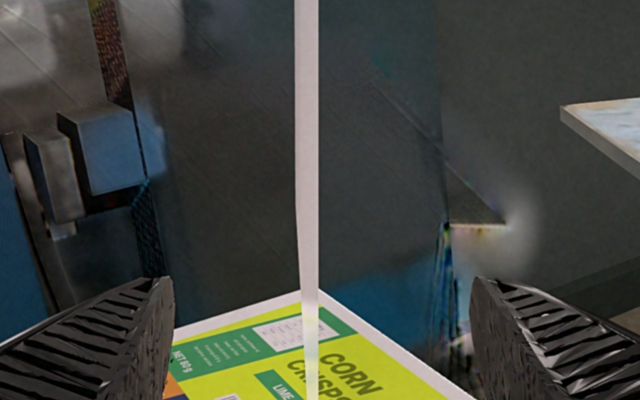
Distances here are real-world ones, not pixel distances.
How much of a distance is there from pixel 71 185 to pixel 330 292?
0.59 metres

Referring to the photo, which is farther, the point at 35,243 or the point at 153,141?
the point at 35,243

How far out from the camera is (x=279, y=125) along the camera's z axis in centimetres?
169.2

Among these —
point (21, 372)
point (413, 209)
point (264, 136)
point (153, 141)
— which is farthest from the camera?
point (413, 209)

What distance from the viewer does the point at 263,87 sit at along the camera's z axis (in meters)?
1.66

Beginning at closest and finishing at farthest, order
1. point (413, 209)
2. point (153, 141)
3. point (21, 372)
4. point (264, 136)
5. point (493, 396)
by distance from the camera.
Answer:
point (21, 372) < point (493, 396) < point (153, 141) < point (264, 136) < point (413, 209)

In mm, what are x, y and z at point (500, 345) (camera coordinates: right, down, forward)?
(27, 22, 128)

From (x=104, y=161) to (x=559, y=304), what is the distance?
4.924ft

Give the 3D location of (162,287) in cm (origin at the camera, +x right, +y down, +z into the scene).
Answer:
(-2.5, 1.4, 13.5)

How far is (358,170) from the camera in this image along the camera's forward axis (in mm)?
1802

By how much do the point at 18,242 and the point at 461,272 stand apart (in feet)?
3.42

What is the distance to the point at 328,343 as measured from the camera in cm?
69.5

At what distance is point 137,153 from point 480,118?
814mm

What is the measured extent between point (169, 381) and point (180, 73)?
0.99 m

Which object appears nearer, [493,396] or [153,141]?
[493,396]

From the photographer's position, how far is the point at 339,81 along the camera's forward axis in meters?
1.74

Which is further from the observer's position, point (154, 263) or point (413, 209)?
point (413, 209)

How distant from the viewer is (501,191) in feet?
6.74

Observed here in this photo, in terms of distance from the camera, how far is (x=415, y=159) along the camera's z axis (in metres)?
1.87

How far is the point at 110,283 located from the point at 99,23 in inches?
21.60

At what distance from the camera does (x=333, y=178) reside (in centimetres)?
177.8

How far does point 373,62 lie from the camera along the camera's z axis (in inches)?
69.41

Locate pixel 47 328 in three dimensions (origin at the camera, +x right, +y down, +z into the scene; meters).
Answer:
(-0.039, 0.018, 0.120)
